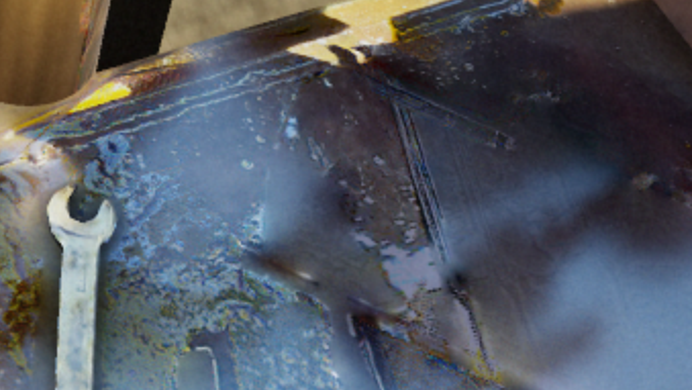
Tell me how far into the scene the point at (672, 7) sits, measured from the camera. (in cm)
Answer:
87
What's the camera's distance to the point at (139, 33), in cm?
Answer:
106
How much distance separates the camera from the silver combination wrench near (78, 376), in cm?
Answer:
61
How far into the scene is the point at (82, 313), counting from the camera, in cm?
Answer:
63
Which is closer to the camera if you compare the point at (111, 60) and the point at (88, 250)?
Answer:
point at (88, 250)
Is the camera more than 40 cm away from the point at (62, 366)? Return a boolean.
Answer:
True
